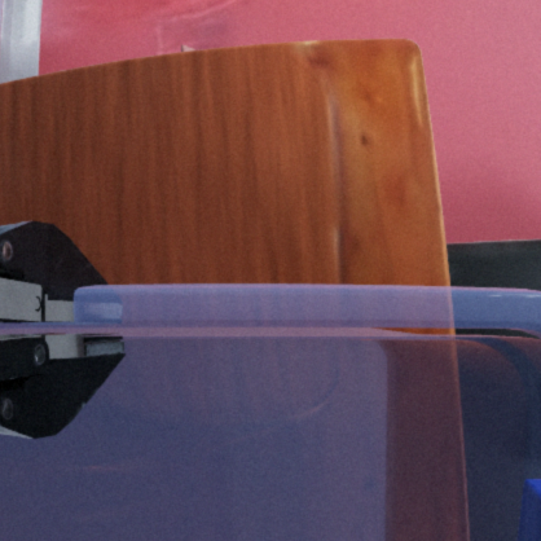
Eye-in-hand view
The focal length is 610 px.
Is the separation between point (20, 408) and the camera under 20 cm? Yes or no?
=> Yes.
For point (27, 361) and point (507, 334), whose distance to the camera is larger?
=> Point (507, 334).
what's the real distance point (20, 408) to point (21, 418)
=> Approx. 0.2 cm.
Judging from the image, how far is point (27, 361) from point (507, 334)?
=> Approx. 85.8 cm.
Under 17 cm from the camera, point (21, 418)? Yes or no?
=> Yes.
